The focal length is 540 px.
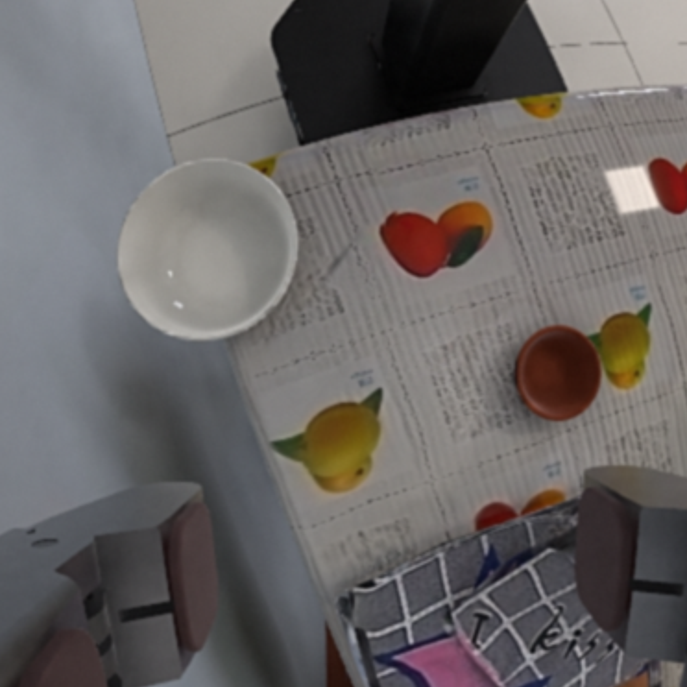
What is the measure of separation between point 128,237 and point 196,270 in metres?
0.064

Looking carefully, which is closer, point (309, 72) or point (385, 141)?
point (385, 141)

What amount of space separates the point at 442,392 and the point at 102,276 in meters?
0.368

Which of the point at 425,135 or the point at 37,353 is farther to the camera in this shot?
the point at 425,135

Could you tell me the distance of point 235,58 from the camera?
114.9 cm

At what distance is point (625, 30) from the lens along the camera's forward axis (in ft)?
3.877

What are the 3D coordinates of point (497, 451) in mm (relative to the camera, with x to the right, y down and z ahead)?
(126, 86, 418)

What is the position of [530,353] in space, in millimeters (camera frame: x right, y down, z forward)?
(149, 6, 412)

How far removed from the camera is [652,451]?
0.423m

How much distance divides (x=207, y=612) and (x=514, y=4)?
77.7 centimetres

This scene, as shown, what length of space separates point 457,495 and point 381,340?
141 millimetres

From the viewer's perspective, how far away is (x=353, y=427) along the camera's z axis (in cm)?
41.5

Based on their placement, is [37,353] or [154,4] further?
[154,4]

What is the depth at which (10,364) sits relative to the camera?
307mm

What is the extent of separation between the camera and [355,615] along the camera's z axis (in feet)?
1.184

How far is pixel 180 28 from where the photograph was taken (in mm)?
1145

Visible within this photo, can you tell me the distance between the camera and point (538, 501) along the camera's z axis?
42.0 cm
